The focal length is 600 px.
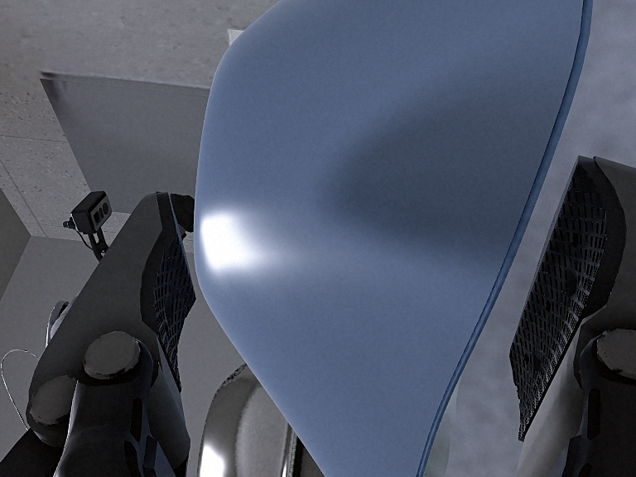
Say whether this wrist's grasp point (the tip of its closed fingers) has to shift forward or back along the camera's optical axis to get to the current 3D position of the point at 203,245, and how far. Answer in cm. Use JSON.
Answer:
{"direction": "forward", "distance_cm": 2.8}

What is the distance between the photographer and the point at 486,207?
0.321 feet

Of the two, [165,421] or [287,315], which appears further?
[287,315]

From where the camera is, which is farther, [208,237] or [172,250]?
[208,237]

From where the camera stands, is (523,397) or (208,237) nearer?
(523,397)

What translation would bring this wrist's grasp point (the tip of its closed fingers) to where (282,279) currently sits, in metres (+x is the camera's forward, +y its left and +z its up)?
(0.007, 0.018, -0.019)

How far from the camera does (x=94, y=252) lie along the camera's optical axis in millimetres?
855

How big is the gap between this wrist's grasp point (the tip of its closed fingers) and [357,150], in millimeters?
17

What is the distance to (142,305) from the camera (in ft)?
0.334

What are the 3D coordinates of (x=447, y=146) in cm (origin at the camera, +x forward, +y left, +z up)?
(10.2, -2.2, 1.6)

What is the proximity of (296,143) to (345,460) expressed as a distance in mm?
80

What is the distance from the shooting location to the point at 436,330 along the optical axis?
0.367 ft

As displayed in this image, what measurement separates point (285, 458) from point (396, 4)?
200mm

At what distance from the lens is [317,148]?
0.125 metres

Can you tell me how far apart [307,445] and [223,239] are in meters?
0.065

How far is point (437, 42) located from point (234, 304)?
0.281 ft

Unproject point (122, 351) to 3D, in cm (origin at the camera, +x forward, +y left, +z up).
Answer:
(8.5, 2.8, -1.6)

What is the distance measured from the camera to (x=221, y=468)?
26.9 cm

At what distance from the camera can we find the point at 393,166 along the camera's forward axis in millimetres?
111

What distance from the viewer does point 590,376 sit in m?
0.076

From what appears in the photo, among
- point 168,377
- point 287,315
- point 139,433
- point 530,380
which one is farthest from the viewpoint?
point 287,315

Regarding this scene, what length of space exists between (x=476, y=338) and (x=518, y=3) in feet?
0.185

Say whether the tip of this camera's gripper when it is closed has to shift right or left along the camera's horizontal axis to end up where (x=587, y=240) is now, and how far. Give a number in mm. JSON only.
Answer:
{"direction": "right", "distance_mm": 33}

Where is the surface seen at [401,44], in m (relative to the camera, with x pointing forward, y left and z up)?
(0.113, -0.016, 0.037)

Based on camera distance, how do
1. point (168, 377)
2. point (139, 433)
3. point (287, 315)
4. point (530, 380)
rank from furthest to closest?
point (287, 315), point (530, 380), point (168, 377), point (139, 433)

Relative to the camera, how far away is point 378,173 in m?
0.114
